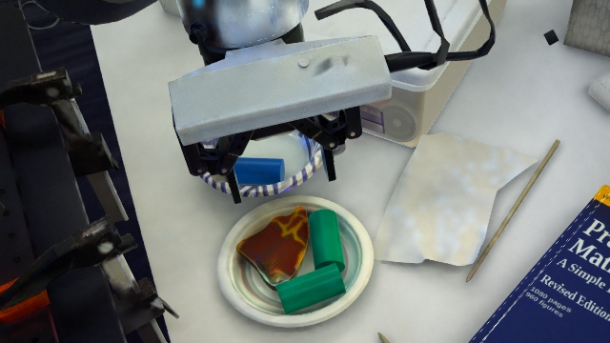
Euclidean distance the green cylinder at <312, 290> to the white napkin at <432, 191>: 181 mm.
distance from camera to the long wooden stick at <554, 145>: 766 mm.
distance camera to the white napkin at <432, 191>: 742 mm.
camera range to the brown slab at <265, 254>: 693 mm.
